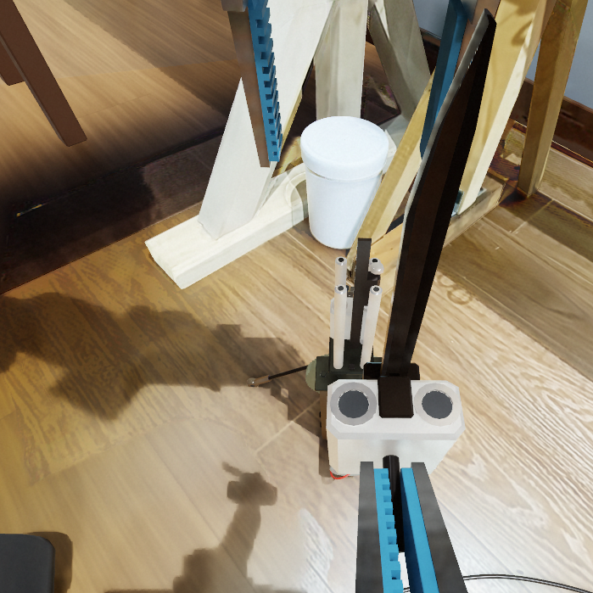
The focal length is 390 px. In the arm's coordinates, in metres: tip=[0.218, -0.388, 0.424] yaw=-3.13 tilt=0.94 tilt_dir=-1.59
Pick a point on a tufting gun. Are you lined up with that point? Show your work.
Tufting gun: at (355, 316)
Spot straight below the gripper: (347, 561)
Gap right in the image ~ -0.003 m
Gap up in the image ~ 0.145 m
Image right, in the arm's axes = (cos(yaw), sin(yaw)) = (cos(-3.13), sin(-3.13)) = (-1.000, -0.012)
Image up, in the arm's axes = (-sin(yaw), cos(yaw)) = (0.012, -1.000)
Move = gap right * image right + gap up * image up = -0.003 * (-1.000, -0.012) + 0.145 * (0.012, -1.000) = (0.005, -0.145) m
Target = tip + move = (0.218, -0.388) + (0.005, -0.145) = (0.223, -0.533) m
Distance to move = sqrt(0.005**2 + (-0.145)**2) = 0.145 m
Lined up (within 0.02 m)? 0.145 >= 0.02, so no
